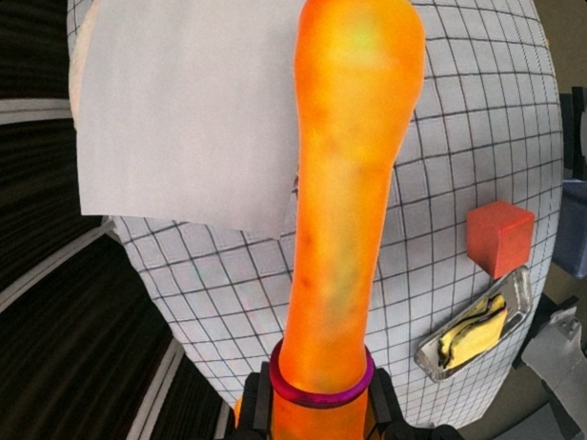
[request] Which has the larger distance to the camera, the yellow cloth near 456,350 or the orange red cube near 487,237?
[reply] yellow cloth
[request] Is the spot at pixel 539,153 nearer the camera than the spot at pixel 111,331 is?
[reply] yes
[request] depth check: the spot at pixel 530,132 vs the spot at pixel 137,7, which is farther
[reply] spot at pixel 530,132
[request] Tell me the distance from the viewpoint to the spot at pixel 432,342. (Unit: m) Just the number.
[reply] 0.354
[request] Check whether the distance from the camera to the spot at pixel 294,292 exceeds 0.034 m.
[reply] yes
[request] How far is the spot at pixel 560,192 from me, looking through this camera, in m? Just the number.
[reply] 0.266
